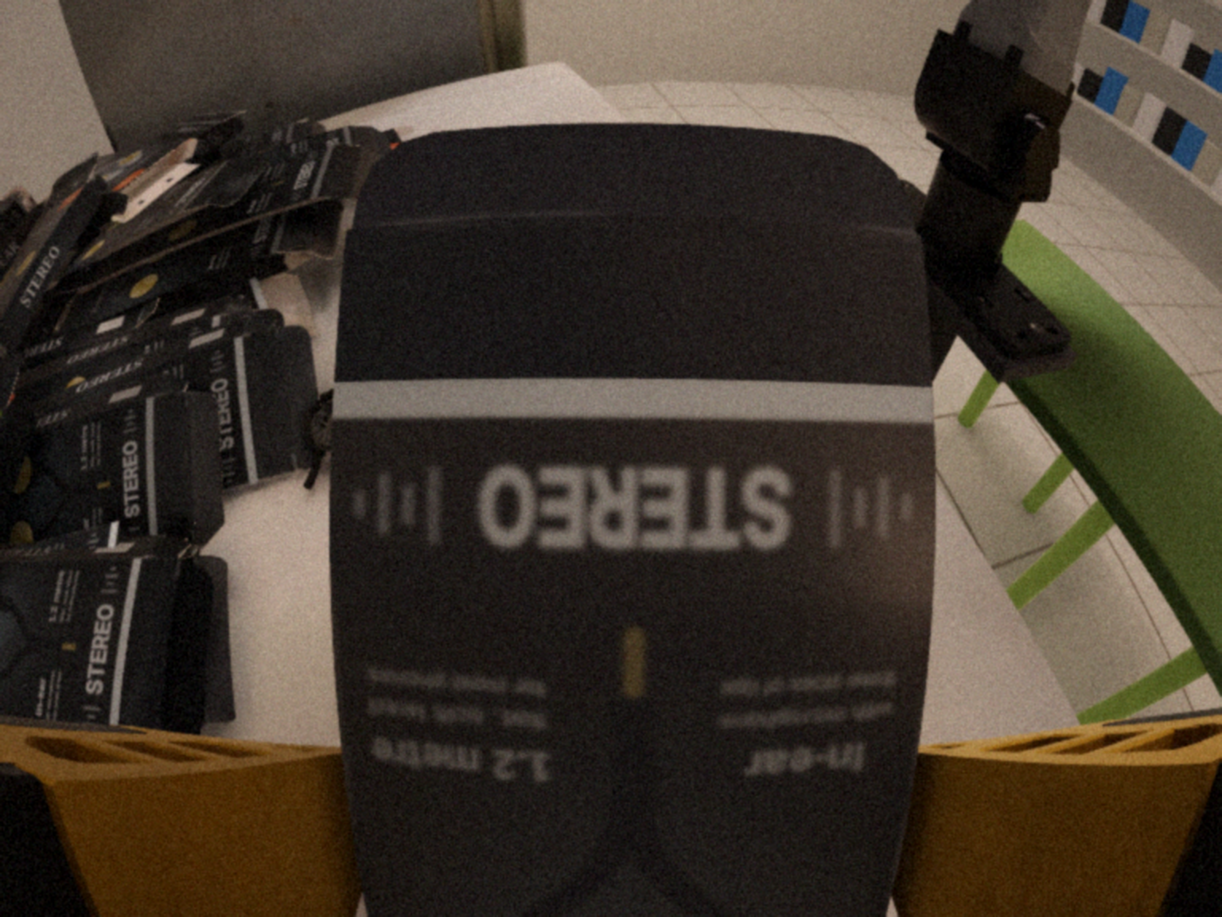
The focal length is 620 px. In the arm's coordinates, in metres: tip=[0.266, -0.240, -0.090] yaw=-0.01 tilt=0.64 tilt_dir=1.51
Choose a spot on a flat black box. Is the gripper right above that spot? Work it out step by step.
Flat black box: pixel (46, 346)
Spot straight below the gripper: (624, 816)
Error right in the image ≈ -0.335 m
Error up in the image ≈ 0.203 m
Image right, in the arm's axes = (cos(yaw), sin(yaw)) = (cos(-0.01), sin(-0.01)) = (1.000, -0.010)
Image up, in the arm's axes = (-sin(yaw), cos(yaw)) = (0.010, 1.000)
Move = error right × image right + error up × image up = -0.335 × (1.000, -0.010) + 0.203 × (0.010, 1.000) = (-0.333, 0.206) m
New position = tip + move = (0.266, -0.240) + (-0.333, 0.206) = (-0.067, -0.034) m
Length of the move = √((-0.333)² + 0.206²) = 0.392 m
Lined up (within 0.02 m)? 0.392 ≥ 0.02, so no
